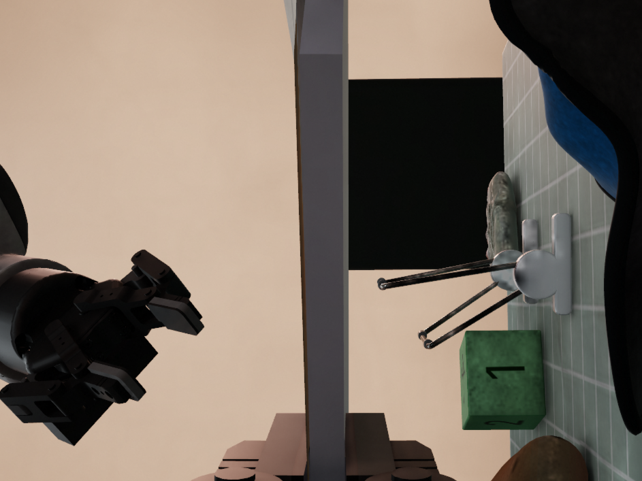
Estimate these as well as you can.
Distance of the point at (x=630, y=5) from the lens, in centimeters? about 33.3 centimeters
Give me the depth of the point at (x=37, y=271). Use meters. about 0.707 meters
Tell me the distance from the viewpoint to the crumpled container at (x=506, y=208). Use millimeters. about 956 millimeters
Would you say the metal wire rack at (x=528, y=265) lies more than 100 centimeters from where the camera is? no
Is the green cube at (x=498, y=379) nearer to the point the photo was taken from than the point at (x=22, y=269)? no
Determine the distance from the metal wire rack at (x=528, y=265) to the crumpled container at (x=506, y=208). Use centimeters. about 25.0 centimeters
